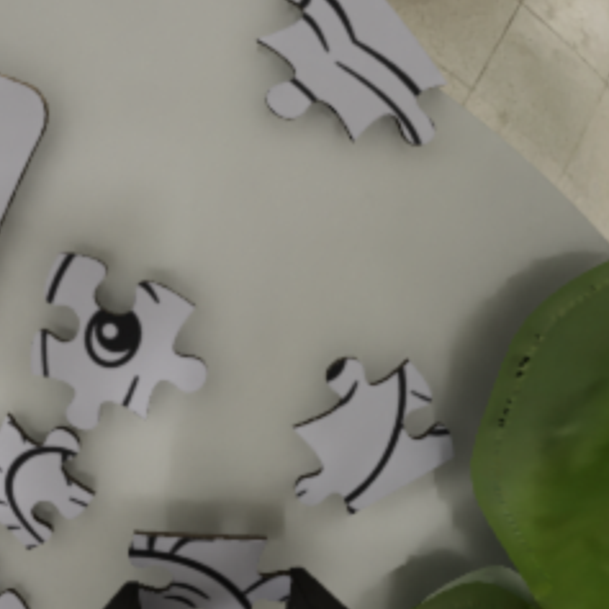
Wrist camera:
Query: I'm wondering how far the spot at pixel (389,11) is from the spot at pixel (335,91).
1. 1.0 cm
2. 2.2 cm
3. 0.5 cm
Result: 2
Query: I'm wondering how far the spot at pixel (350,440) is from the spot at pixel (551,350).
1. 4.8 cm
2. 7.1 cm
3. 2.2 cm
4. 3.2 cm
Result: 1
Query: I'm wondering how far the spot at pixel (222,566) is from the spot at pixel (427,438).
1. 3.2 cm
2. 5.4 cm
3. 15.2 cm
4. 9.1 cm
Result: 2
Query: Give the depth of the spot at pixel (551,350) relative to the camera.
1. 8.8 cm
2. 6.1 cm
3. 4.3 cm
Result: 1
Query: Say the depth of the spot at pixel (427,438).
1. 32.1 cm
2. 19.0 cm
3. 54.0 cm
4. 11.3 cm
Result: 4
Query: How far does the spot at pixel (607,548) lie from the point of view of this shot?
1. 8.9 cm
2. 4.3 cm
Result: 1
